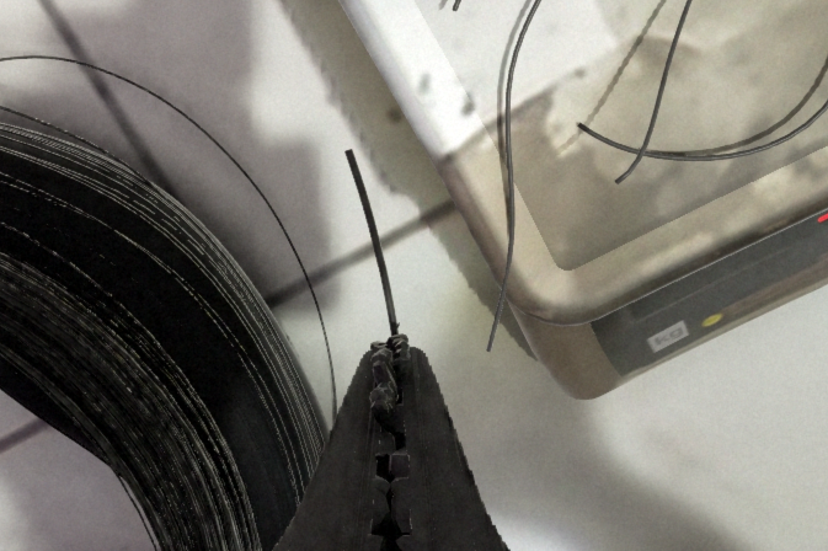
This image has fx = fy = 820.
**Question:** Would a 14 centimetres advance of the TCP along its approach vector fall short of the loose tie wires at (644,146)?
1) No
2) Yes
**Answer:** 1) No

**Question:** is the gripper right of the loose tie wires at (644,146)
1) Yes
2) No
**Answer:** 2) No

